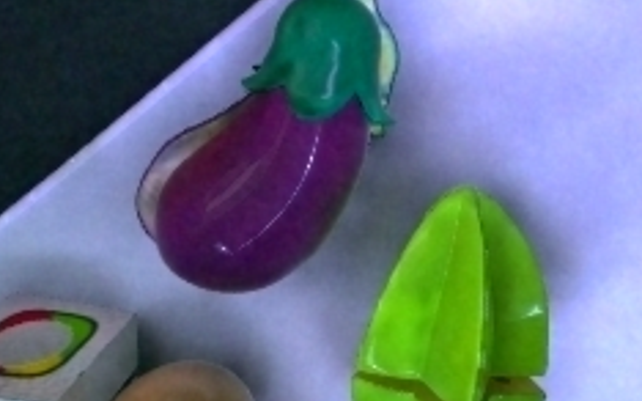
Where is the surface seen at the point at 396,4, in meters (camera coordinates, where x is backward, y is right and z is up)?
(-0.119, 0.019, 0.047)

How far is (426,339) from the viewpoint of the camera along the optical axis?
4.61 inches

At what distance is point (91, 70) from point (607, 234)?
14.8 centimetres

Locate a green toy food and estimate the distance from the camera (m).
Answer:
(456, 267), 0.112 m

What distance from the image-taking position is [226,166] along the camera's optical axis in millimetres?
113

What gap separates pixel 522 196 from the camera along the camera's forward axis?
130mm

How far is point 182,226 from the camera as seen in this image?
4.57 inches

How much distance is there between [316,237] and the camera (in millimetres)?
119

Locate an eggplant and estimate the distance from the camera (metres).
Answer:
(283, 168), 0.108 metres

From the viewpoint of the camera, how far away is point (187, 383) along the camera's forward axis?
0.15 metres

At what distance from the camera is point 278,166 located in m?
0.11

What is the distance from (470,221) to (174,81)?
3.26 inches

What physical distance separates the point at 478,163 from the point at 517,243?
0.03m

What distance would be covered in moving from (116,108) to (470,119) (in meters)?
0.10

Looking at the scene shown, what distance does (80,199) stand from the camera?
16.1 centimetres

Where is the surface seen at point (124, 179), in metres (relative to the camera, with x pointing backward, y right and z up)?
(-0.155, -0.050, 0.006)
